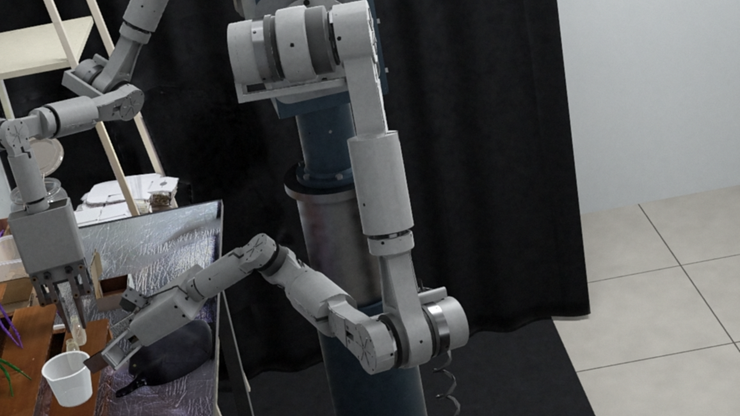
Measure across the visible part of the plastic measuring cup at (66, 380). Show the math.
Physical size ≈ 8.3 cm
Edge pixels: (64, 352), (69, 406)
Size in pixels = √((69 - 64)² + (406 - 352)²) = 54 px
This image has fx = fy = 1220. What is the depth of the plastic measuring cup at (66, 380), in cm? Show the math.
Distance = focal length × physical size / size in pixels = 1220 × 8.3 / 54 = 187.5 cm
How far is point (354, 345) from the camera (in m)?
1.444
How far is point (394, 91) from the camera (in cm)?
297.0
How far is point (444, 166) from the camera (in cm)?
304.5
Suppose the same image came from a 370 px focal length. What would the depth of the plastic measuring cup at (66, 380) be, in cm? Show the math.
Distance = focal length × physical size / size in pixels = 370 × 8.3 / 54 = 56.9 cm
